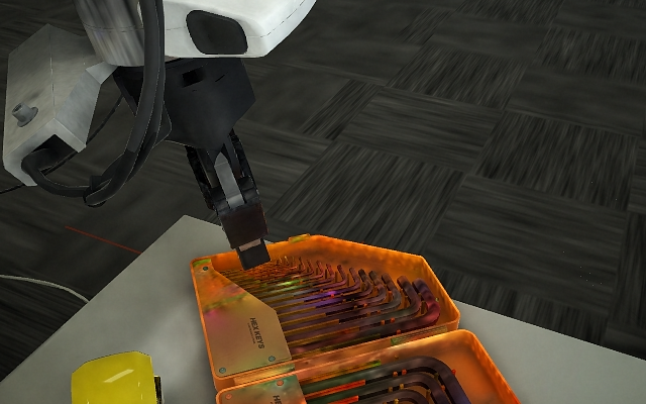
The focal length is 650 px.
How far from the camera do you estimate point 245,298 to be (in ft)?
1.641

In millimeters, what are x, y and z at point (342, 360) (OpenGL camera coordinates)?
(14, -110, -450)

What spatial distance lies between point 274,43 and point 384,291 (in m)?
0.252

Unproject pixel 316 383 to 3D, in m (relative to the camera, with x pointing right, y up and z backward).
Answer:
(-0.004, -0.123, -0.439)

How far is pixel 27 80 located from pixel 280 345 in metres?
0.239

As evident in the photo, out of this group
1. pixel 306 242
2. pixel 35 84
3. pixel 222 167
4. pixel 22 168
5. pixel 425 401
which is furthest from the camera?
pixel 306 242

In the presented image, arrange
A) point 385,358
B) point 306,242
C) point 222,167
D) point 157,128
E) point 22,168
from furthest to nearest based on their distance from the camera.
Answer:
1. point 306,242
2. point 385,358
3. point 222,167
4. point 22,168
5. point 157,128

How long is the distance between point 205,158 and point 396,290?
20.2 cm

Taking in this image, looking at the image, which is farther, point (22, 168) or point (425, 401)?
point (425, 401)

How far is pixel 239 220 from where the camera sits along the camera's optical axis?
1.295ft

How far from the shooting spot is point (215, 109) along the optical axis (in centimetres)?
37.6

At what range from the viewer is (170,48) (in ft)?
1.097

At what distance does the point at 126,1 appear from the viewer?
321 mm

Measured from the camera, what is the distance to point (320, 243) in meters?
0.566

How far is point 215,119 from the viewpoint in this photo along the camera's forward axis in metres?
0.379

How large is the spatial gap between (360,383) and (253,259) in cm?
11.6

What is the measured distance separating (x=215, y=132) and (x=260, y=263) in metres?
0.128

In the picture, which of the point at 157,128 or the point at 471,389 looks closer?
the point at 157,128

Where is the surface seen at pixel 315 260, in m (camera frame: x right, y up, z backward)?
(-0.007, -0.050, -0.561)

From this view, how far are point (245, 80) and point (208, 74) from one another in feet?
0.107

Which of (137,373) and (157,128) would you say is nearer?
(157,128)

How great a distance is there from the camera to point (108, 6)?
32.4 cm

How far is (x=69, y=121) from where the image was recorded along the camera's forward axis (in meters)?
0.319
